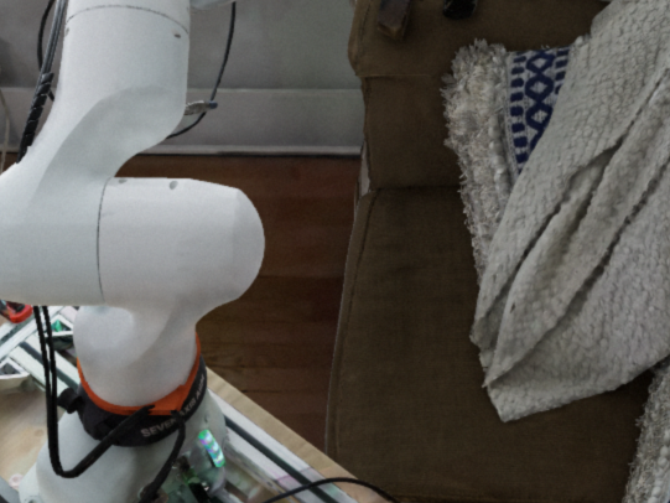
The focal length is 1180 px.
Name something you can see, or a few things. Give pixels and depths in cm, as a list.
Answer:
- blanket [569,255]: 159.8 cm

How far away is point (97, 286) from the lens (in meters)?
0.968

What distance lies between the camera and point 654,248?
1526 mm

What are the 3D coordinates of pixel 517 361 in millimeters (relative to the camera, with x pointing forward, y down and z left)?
(1644, 152, -253)

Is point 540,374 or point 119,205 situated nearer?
point 119,205

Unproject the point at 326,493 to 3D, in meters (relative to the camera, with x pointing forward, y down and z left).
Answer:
(1.247, 0.253, 0.009)

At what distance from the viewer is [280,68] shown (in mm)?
2379

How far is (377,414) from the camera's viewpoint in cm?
164.0

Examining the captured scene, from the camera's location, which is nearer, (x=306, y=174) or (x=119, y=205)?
(x=119, y=205)

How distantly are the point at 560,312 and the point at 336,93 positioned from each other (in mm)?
941

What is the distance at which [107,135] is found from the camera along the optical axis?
3.272ft

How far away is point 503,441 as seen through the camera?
1.600 metres

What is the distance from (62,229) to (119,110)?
113 mm

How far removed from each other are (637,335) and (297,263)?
36.57 inches

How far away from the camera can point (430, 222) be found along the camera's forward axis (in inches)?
72.13

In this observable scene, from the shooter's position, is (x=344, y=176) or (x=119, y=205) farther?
(x=344, y=176)

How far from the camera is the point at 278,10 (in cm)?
225.8

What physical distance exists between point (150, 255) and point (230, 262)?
0.212 feet
